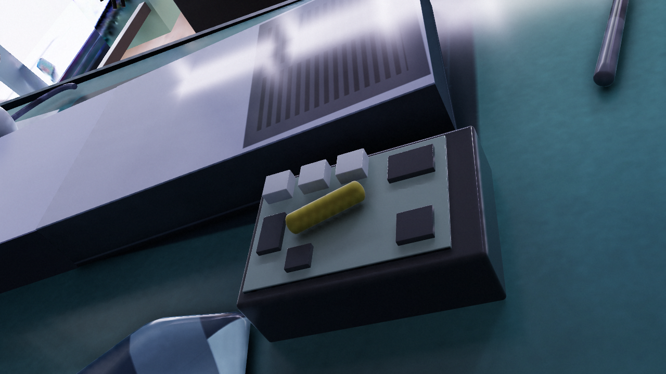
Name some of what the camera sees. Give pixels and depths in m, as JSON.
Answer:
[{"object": "dark slender rod", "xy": [607, 76], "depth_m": 0.318}]

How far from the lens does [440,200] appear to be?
0.897 feet

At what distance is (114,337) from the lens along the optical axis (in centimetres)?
36.1

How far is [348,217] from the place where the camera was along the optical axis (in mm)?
291

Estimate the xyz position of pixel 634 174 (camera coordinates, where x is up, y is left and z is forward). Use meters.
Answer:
(0.006, -0.130, 0.281)

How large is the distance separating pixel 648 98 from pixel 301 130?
0.170 meters

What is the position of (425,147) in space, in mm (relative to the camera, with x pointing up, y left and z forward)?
(18, -42, 296)

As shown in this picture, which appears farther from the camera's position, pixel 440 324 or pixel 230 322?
pixel 230 322

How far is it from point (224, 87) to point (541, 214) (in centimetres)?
22.2

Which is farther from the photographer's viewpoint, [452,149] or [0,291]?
[0,291]

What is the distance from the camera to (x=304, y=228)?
0.958 feet

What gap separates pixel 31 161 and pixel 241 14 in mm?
601

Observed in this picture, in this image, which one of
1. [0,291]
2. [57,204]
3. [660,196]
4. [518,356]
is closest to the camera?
[518,356]

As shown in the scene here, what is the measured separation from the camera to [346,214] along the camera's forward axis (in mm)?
293

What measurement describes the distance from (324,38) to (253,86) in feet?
0.176

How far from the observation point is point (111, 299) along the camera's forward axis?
0.386 m

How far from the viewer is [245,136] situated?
365 mm

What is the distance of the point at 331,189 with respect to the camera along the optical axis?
31.0cm
